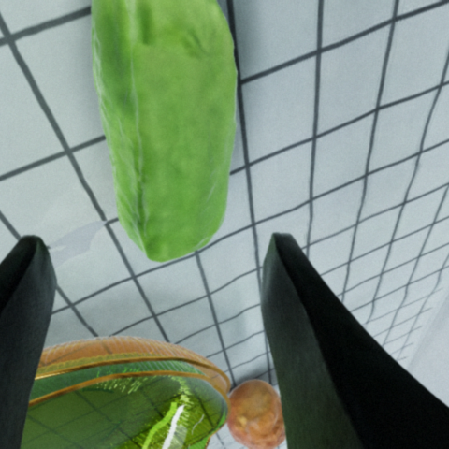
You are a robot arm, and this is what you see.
The side offset from the fingertips to the green vegetable near (152, 91) works out to 0.2 centimeters to the left.
Point (135, 33) is located 6.3 centimeters from the end effector's fingertips.
The approach-axis offset between the TCP and the green vegetable near (152, 91) is 3.0 centimeters.
Point (154, 54) lies ahead of the gripper tips, along the gripper axis, by 3.2 centimeters.
